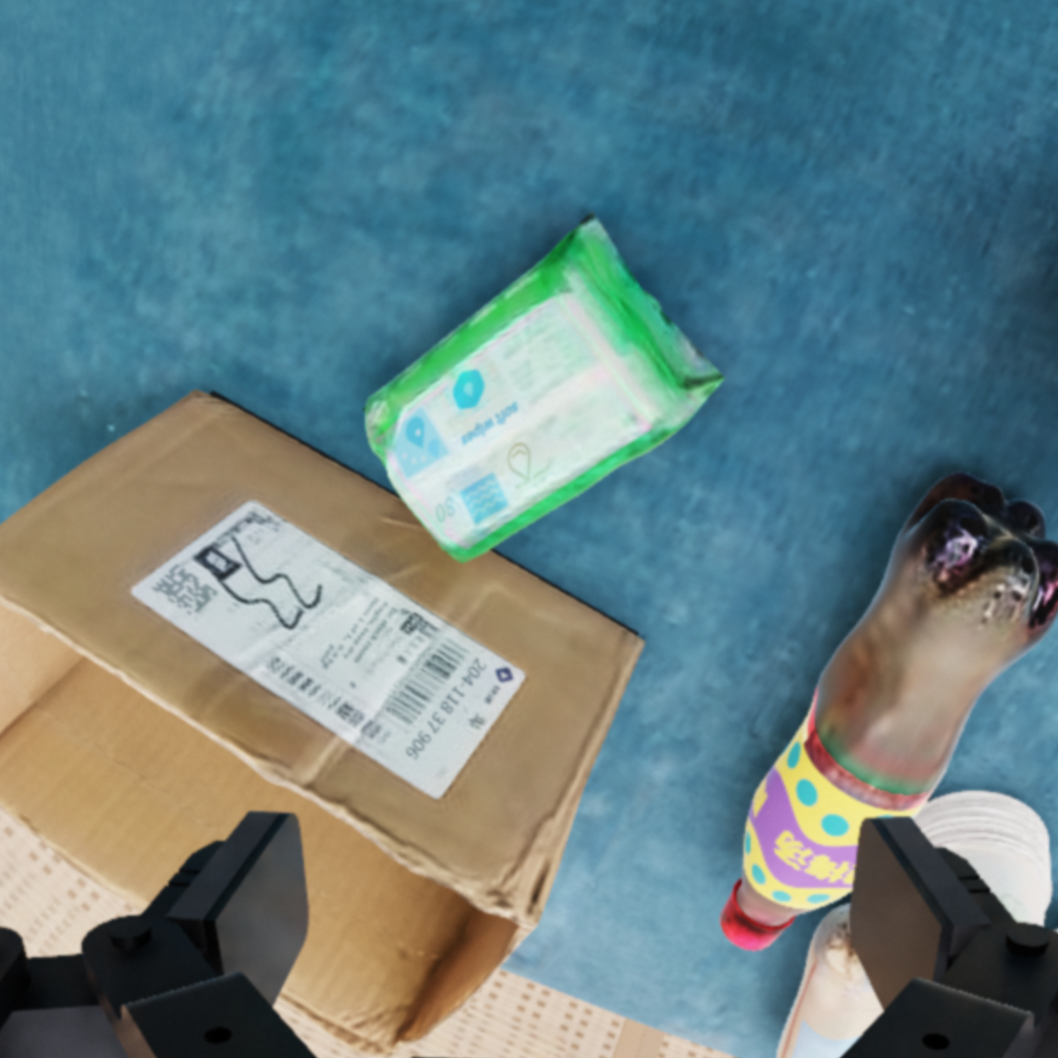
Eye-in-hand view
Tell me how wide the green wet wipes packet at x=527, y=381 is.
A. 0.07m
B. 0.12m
A.
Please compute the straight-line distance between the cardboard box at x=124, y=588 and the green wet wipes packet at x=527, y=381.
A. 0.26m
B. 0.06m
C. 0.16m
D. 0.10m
C.
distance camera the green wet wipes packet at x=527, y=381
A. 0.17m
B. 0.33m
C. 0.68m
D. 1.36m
B.
